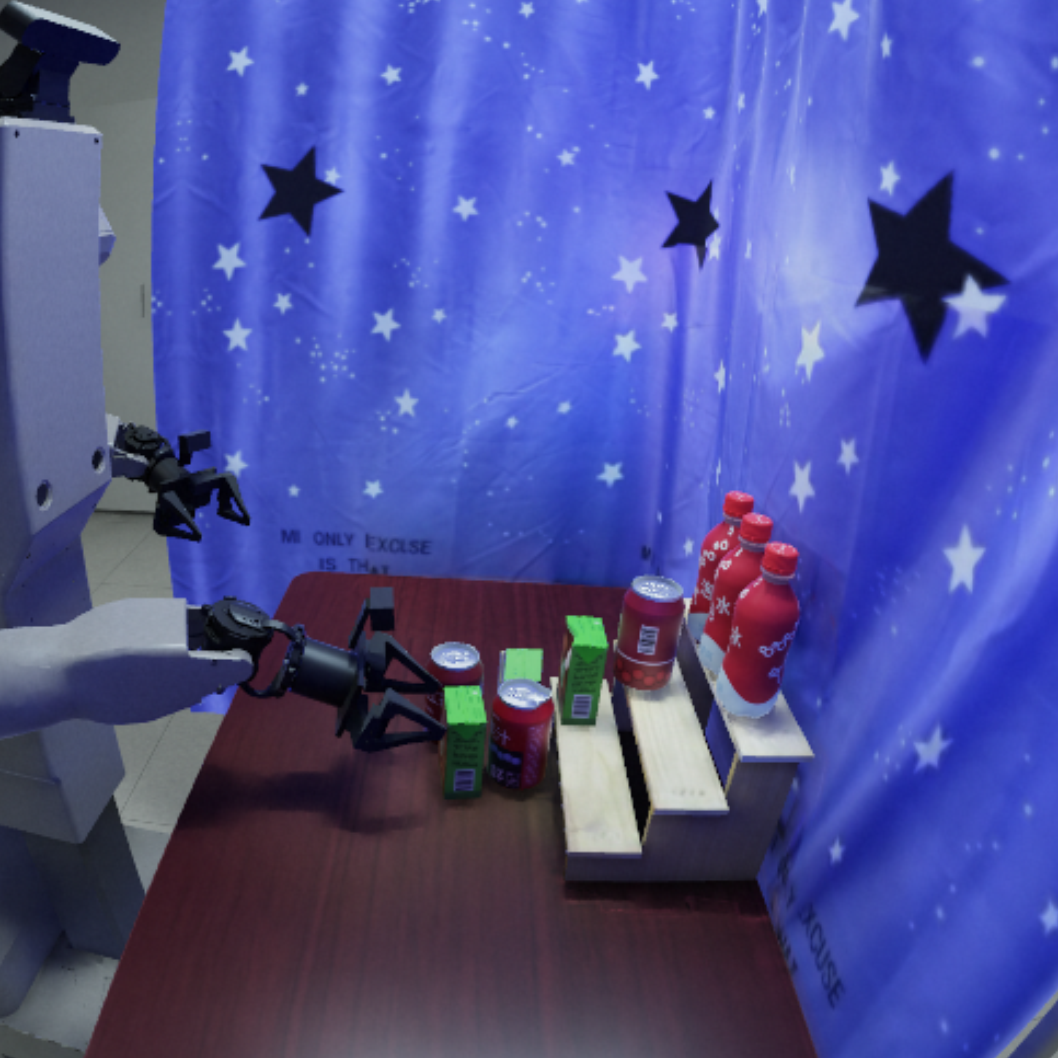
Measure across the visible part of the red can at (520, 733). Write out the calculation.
True span ≈ 12.2 cm
Opposite edges: (516, 790), (524, 679)
Span in pixels = √((524 − 516)² + (790 − 679)²) = 111 px
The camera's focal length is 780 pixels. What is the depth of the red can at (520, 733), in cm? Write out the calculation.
Depth = focal length × true span / span in pixels = 780 × 12.2 / 111 = 85.7 cm
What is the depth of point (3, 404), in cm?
61.9
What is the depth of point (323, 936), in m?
0.626
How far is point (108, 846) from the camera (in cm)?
100.2
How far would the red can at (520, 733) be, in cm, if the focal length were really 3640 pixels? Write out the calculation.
Depth = focal length × true span / span in pixels = 3640 × 12.2 / 111 = 400.1 cm
